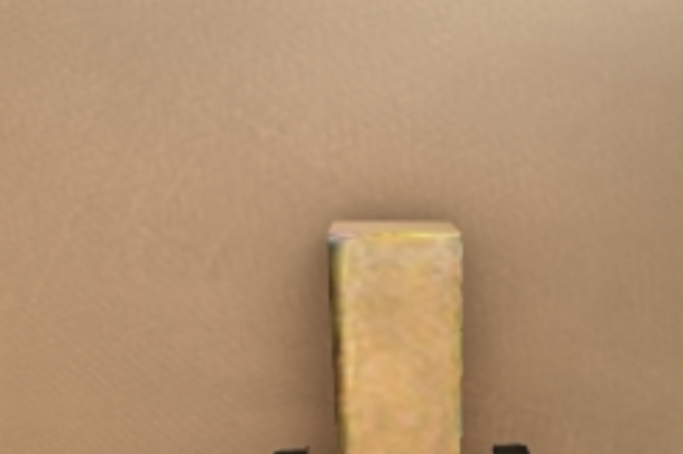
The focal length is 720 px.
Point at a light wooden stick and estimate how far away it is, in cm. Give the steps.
Location: (369, 307)
Edge pixels: (335, 412), (459, 412)
Size in pixels = 459 - 335 = 124 px
Physical size ~ 3.2 cm
Depth = focal length * physical size / size in pixels = 720 * 3.2 / 124 = 18.6 cm
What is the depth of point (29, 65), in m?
0.19
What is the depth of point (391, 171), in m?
0.20
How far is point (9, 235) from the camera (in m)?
0.20
